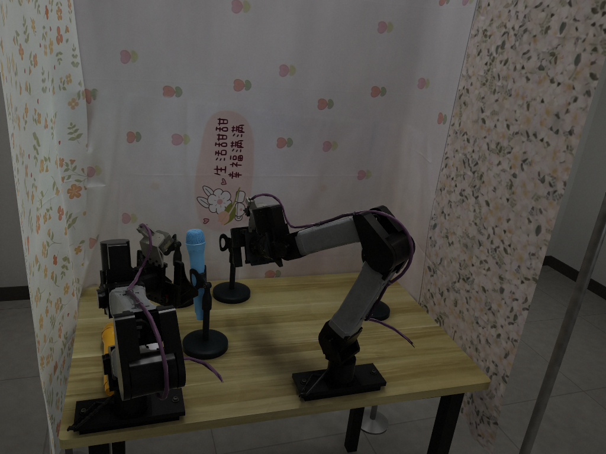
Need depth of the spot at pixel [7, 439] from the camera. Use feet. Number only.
6.1

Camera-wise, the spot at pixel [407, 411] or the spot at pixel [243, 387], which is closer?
spot at pixel [243, 387]

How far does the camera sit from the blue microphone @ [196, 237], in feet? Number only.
3.9

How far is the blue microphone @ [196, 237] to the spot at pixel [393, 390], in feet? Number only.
1.9

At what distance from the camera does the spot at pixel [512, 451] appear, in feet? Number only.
6.7

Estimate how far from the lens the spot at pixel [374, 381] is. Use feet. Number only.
3.8

